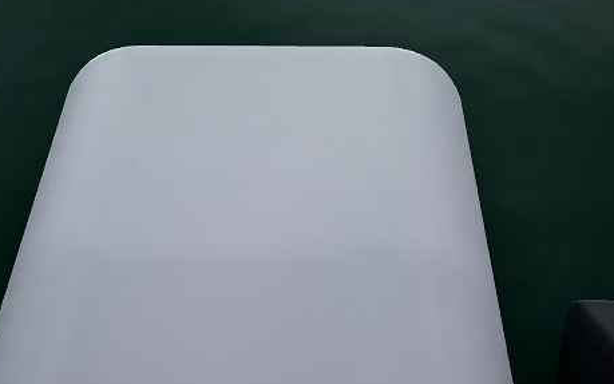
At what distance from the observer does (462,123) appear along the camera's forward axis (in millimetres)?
86

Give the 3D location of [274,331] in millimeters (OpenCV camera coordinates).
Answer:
(-2, 11, 63)

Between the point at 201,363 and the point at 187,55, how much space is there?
1.46 inches

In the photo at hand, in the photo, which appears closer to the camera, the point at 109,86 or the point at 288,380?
the point at 288,380

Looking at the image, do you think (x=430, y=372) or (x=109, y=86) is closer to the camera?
(x=430, y=372)

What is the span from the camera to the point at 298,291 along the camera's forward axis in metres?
0.07

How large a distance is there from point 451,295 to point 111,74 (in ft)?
0.14

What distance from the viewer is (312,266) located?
2.65 inches

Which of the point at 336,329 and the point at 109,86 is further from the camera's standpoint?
the point at 109,86

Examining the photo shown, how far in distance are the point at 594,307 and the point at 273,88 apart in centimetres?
3.7

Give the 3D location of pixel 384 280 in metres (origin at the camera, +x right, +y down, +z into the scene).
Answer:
(0.006, 0.007, 0.067)

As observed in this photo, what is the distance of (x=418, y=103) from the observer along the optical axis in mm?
82

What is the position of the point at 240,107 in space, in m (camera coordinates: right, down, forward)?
(-0.007, -0.008, 0.081)

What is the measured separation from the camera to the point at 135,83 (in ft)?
0.27

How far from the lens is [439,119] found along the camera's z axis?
82mm

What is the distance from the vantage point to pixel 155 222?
0.07 metres

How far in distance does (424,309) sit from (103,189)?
0.099 feet

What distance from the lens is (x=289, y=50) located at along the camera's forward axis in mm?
87

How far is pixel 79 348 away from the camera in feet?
0.20
